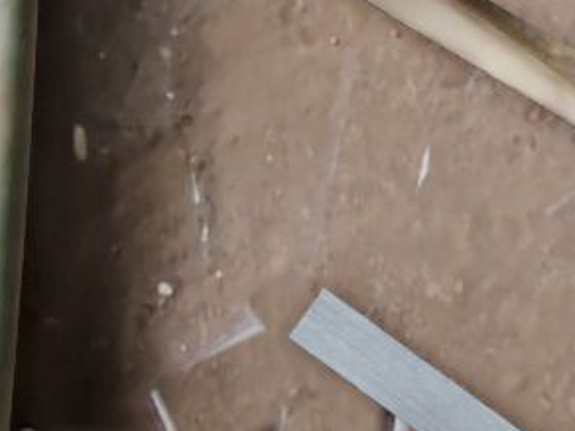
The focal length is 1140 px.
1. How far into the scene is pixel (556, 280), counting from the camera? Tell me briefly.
432 millimetres from the camera.
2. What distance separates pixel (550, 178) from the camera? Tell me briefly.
About 432 millimetres.
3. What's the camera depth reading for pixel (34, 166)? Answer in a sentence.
It's 438 millimetres away.
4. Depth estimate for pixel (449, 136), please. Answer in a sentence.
The camera is 434 millimetres from pixel (449, 136).
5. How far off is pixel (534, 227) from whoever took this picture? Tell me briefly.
432 millimetres.
